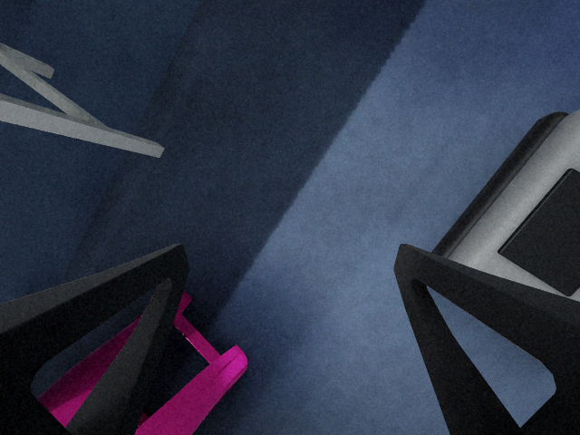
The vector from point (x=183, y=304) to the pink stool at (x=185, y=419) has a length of 32.6 centimetres.
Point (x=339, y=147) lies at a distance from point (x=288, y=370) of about 74.7 centimetres.
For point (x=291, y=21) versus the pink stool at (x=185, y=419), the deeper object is point (x=291, y=21).
